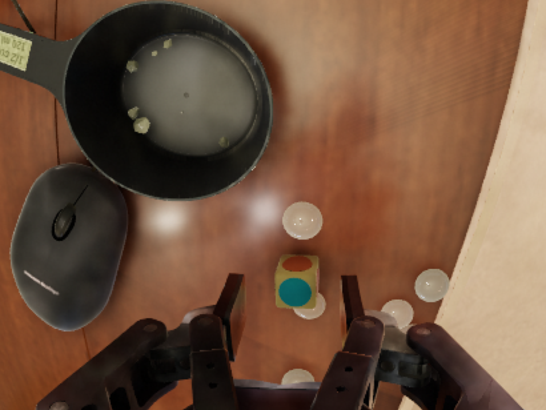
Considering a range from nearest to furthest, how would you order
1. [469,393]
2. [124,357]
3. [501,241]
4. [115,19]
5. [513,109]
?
[469,393]
[124,357]
[115,19]
[513,109]
[501,241]

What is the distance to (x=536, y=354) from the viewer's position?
23.8 centimetres

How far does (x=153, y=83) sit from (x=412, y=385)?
0.174 m

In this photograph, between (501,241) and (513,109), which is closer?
(513,109)

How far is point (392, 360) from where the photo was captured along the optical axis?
0.143 meters

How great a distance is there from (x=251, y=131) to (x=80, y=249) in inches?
4.13

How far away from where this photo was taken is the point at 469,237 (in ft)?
0.715

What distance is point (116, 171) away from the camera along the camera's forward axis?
190mm

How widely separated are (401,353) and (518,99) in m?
0.138

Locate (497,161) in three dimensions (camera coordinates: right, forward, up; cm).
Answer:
(11.2, 20.4, 2.1)

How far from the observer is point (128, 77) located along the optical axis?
0.208m

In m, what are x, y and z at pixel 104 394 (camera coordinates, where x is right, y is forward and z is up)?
(-0.049, 0.116, -0.055)

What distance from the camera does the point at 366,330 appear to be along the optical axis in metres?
0.144

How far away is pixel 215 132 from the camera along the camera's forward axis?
0.212m

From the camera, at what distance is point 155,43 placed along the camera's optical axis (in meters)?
0.202

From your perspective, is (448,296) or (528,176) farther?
(448,296)

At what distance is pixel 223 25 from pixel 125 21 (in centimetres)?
4.7
